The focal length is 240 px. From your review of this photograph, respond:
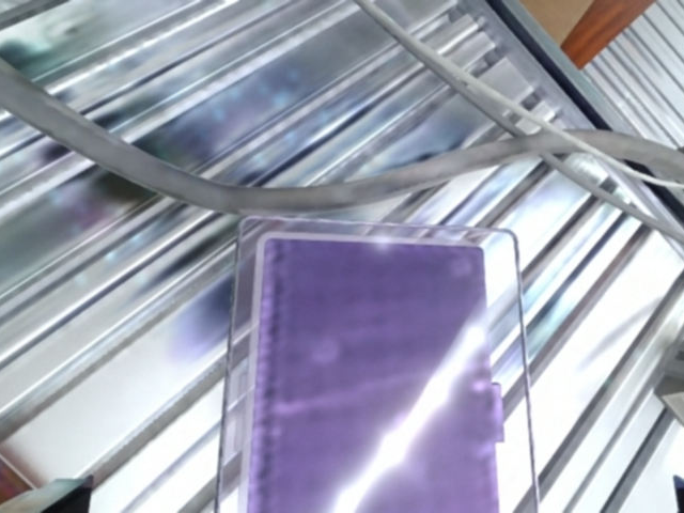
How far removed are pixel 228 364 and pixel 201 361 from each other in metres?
0.07

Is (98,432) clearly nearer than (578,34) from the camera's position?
Yes

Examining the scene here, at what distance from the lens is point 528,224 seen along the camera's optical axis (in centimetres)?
13.9

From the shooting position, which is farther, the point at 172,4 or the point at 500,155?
the point at 172,4

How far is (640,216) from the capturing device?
4.96 inches

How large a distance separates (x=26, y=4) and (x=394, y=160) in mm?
205

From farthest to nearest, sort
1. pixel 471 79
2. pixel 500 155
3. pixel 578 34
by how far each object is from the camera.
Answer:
pixel 578 34, pixel 500 155, pixel 471 79

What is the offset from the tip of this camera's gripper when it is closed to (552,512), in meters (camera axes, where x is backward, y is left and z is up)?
(-0.062, -0.104, -0.089)

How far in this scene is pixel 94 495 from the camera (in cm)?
11.3

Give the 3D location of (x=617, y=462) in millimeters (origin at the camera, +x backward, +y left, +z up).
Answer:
(-123, -159, -118)

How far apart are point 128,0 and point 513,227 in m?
0.25

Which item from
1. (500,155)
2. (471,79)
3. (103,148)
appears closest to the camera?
(471,79)

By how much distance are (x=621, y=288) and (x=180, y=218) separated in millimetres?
262

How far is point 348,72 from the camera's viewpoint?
147mm

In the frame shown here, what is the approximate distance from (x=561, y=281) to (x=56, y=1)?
329 millimetres

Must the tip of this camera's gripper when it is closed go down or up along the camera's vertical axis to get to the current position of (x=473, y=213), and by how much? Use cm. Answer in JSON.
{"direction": "up", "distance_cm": 7.4}

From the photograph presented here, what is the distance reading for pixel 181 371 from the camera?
0.396 ft

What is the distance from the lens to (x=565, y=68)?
0.16m

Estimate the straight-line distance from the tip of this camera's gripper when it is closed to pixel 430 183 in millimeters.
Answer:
114

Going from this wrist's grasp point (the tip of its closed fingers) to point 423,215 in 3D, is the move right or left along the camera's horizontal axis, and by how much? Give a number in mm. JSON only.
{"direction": "right", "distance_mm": 40}

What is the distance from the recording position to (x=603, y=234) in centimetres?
14.3

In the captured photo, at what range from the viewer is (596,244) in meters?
0.14

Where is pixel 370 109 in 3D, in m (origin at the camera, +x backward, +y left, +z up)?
(-0.145, -0.019, 0.089)

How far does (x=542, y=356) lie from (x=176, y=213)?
22.3 cm

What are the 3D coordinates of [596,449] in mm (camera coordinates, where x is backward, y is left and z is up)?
(-123, -147, -110)

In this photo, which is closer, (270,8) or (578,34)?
(270,8)

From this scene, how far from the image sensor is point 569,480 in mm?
121
